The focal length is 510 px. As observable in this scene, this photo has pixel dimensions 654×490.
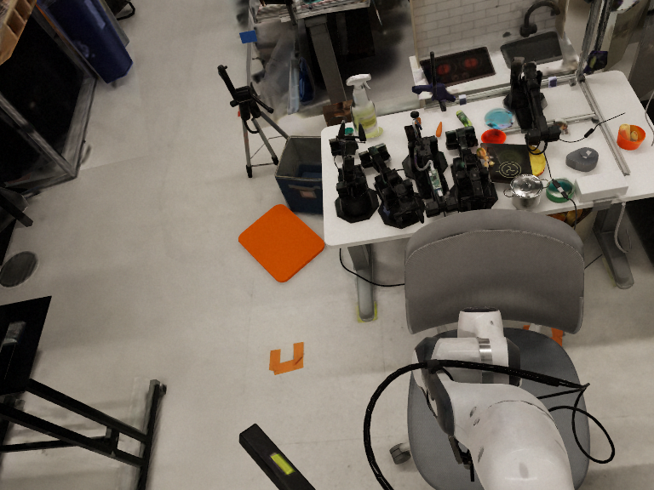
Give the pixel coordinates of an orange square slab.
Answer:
(264, 237)

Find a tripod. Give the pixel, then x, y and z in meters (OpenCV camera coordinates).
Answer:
[245, 96], at (-0.382, -0.701, 2.413)

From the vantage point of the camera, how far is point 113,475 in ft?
7.095

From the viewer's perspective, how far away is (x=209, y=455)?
210.6 centimetres

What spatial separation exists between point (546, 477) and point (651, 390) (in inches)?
65.55

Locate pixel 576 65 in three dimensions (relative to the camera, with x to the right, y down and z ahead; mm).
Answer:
(991, -716, 1974)

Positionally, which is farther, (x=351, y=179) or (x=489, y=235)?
(x=351, y=179)

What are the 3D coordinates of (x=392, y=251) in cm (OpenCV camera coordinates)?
(32.1, 3.1, 244.1)

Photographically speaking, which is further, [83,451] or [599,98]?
[83,451]

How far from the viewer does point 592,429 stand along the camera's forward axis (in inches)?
71.05

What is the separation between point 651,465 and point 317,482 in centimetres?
118.7

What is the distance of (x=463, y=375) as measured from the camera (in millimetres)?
834

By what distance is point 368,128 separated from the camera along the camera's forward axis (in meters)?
1.944

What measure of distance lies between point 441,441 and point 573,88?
1.384 m

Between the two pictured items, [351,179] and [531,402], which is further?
[351,179]

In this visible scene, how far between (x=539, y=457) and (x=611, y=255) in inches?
73.62

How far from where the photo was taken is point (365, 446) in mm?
648

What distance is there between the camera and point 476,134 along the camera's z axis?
1864 mm

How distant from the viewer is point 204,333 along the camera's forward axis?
2441mm
